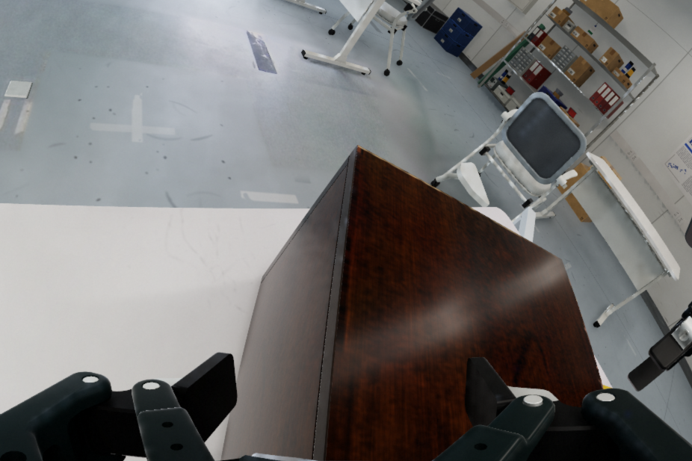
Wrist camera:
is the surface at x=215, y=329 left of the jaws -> Yep
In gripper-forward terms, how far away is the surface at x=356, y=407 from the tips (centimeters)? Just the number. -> 0.9
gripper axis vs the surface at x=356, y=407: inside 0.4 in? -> Nope
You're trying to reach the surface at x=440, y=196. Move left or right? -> right
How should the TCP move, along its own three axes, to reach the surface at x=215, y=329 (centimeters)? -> left by 14.9, down by 4.6, forward by 19.1
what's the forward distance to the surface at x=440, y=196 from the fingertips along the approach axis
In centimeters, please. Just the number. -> 16.1
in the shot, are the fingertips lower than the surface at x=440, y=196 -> Yep
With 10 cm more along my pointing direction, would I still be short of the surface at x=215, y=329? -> Yep
